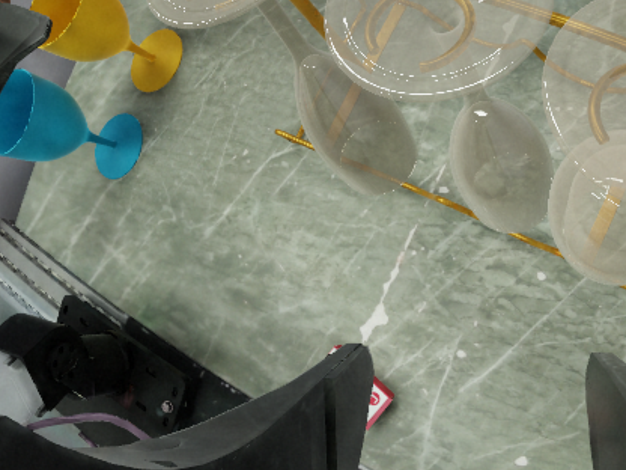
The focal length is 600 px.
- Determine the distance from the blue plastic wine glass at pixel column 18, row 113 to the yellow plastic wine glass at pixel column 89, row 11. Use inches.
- 5.6in
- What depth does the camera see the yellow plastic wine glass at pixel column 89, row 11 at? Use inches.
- 19.9in or so.
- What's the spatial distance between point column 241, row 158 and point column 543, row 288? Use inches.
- About 12.5in, straight-line.
